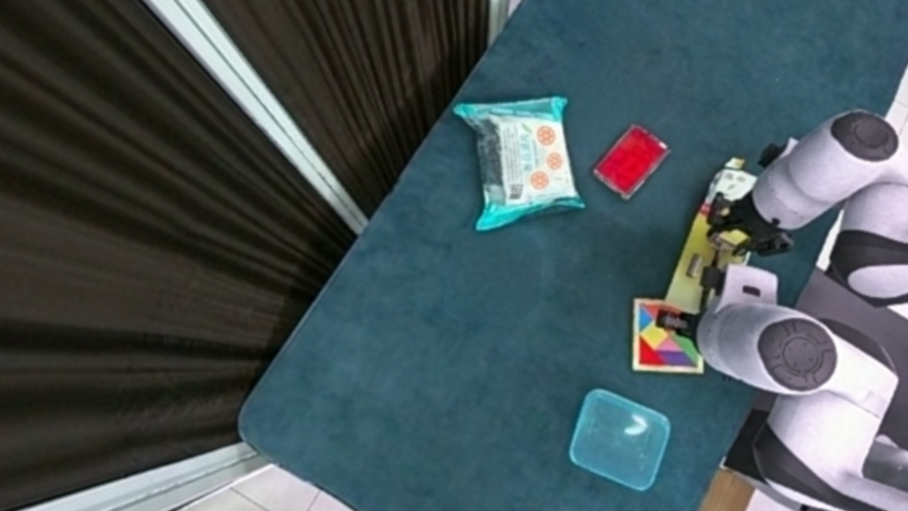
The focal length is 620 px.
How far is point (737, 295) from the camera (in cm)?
72.8
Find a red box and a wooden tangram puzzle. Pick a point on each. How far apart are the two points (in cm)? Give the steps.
Red box: at (642, 161), depth: about 110.0 cm
Wooden tangram puzzle: at (635, 321), depth: about 104.5 cm
Gap across the image: about 27.6 cm
Depth gap = 110.0 - 104.5 = 5.5 cm
Distance = sqrt(gap across the image^2 + depth gap^2) = sqrt(27.6^2 + 5.5^2) = 28.1 cm
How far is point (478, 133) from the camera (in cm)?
108.2
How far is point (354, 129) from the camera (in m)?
1.14
